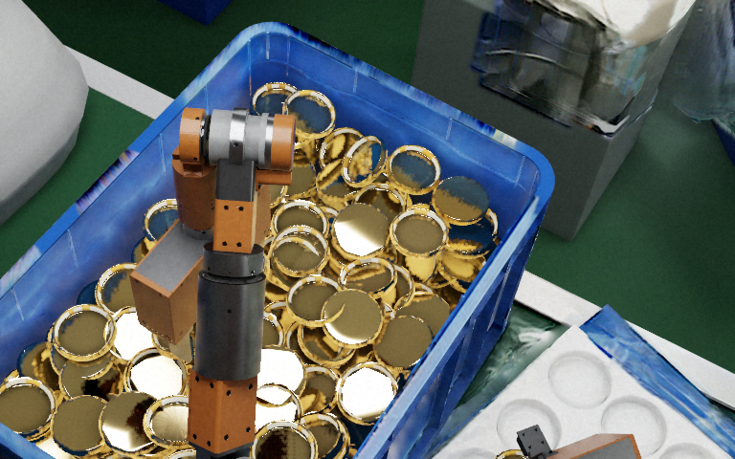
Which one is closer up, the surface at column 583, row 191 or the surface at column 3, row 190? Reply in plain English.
Comparing the surface at column 583, row 191 with the surface at column 3, row 190, the nearer to the camera is the surface at column 3, row 190.
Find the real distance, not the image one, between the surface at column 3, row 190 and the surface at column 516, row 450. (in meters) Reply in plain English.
Measured point to point, the surface at column 3, row 190 and the surface at column 516, row 450 are 0.73 metres apart.
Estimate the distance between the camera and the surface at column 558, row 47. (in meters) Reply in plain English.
In this image, the depth of the surface at column 558, row 47 is roughly 2.20 metres.
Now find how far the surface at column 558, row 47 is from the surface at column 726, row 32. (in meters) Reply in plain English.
The direct distance between the surface at column 726, row 32 and the surface at column 558, row 47 works out to 0.55 metres.
